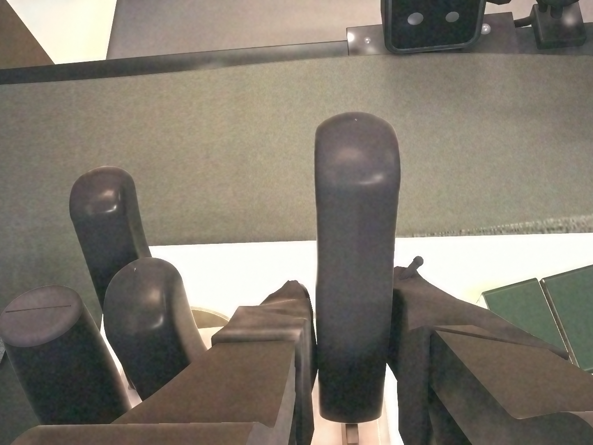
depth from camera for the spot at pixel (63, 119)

Looks like 34.0 centimetres.

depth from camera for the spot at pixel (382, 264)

Looks like 9.6 centimetres.

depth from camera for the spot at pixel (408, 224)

Looks like 30.0 centimetres.

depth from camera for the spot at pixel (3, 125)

Looks like 34.2 centimetres.

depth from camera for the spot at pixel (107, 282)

Looks like 14.5 centimetres.

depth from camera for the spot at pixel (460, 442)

Looks like 9.5 centimetres.

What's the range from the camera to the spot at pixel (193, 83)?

Roughly 33.9 centimetres.

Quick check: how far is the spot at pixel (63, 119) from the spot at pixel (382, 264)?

Approximately 28.3 centimetres.

